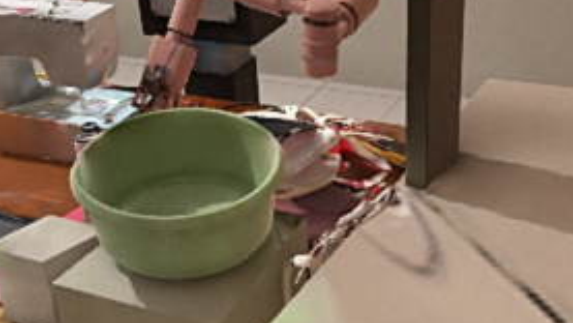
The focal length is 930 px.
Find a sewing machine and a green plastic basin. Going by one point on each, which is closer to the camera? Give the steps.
Sewing machine: pixel (11, 123), depth: about 182.0 cm
Green plastic basin: pixel (203, 160), depth: about 140.2 cm
Comparison: 140.2 < 182.0
Closer to the camera: green plastic basin
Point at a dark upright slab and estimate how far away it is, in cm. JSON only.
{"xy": [435, 152], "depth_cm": 121.2}
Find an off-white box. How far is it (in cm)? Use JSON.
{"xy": [23, 251], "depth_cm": 127.2}
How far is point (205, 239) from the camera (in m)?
1.163
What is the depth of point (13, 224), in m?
1.595
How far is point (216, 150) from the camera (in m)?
1.389
